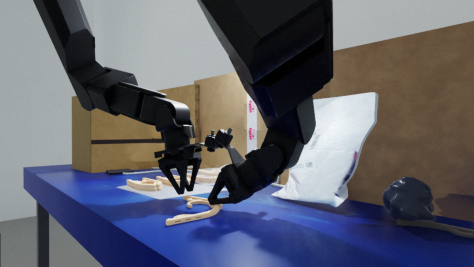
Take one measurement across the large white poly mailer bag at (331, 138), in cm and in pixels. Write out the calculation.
True size: about 26.3 cm
Edges: (307, 201), (348, 95)
Apparent size = sqrt((348 - 307)^2 + (201 - 95)^2) = 114 px
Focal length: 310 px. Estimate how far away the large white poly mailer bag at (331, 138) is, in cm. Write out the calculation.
Depth = focal length * true size / apparent size = 310 * 26.3 / 114 = 71.5 cm
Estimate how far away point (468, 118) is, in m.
0.565
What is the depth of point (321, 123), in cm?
73.0
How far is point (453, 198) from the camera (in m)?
0.583
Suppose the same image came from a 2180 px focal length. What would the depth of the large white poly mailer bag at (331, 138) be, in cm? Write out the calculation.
Depth = focal length * true size / apparent size = 2180 * 26.3 / 114 = 502.9 cm
